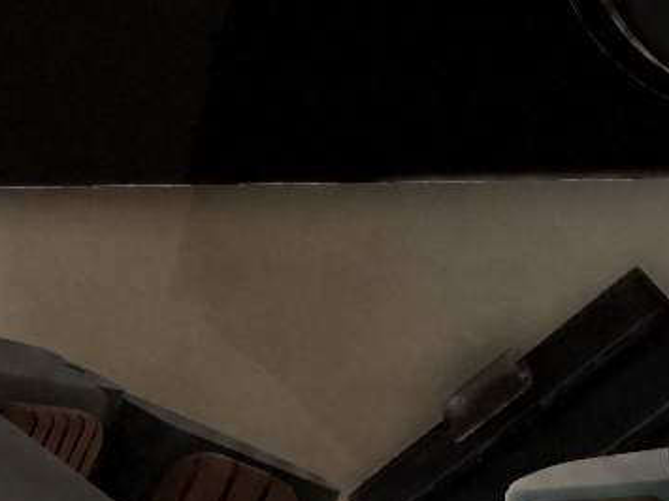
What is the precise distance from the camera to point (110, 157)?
178 mm

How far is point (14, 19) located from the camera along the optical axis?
0.571 ft

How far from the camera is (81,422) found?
0.369 ft

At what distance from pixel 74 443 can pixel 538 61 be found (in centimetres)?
8.2

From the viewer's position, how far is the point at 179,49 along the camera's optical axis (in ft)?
0.565

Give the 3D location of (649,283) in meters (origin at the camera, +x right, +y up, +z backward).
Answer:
(0.042, -0.004, -0.179)

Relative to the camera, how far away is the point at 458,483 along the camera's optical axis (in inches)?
7.57

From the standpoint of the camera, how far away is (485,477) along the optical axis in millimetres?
191

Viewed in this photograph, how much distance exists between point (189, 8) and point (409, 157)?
0.112ft

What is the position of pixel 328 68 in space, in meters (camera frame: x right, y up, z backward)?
(-0.001, 0.023, -0.170)

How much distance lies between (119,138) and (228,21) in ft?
0.072

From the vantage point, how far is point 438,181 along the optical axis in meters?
0.173

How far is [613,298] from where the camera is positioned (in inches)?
7.10

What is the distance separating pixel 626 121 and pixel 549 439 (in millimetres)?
48

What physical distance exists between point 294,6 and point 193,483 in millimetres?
67

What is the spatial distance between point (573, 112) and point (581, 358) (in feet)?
0.119

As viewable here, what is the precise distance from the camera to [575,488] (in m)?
0.131

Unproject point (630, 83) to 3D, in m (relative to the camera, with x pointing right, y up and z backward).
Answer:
(0.037, 0.021, -0.166)
